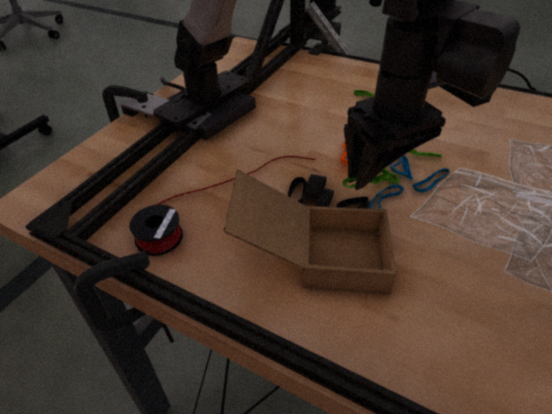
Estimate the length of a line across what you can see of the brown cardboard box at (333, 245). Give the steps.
Actual size ≈ 20.5 cm
Endpoints: (227, 216), (395, 262)
Size in pixels = sqrt((395 - 227)^2 + (262 - 216)^2) = 174 px
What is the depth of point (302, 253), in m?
0.49
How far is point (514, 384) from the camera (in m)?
0.42
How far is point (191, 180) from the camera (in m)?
0.66
